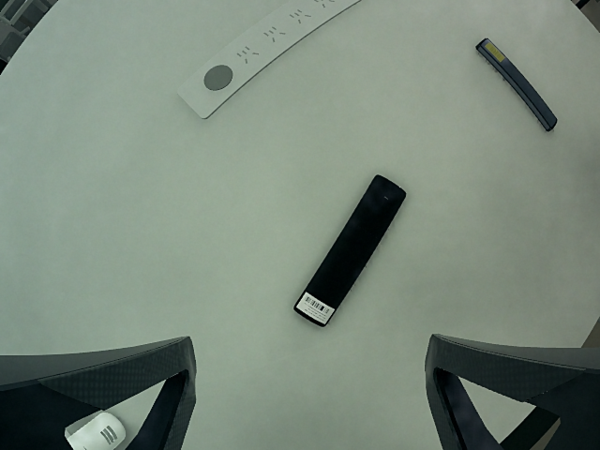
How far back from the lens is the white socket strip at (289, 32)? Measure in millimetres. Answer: 273 mm
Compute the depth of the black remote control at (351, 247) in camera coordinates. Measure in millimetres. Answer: 247 mm
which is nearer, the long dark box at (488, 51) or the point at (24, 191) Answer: The long dark box at (488, 51)
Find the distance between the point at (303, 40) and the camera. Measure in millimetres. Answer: 274 mm
